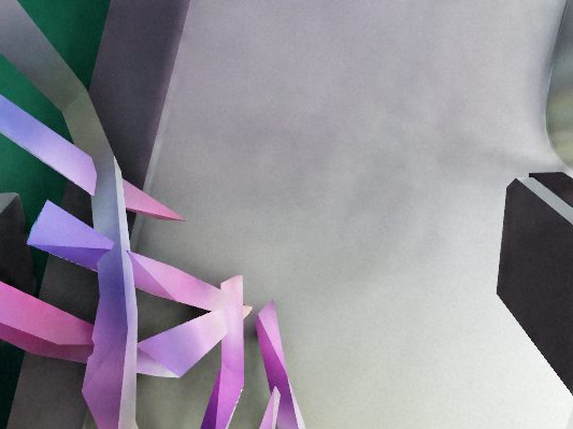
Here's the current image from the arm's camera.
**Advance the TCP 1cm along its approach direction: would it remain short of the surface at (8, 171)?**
yes

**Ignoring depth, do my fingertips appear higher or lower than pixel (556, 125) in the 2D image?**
lower

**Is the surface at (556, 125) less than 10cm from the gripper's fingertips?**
yes

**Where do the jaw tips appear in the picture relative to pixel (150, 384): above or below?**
above

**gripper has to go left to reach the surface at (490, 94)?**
no

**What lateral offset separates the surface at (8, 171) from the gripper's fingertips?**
left 4.1cm

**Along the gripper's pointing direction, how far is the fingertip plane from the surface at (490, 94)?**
1.8cm

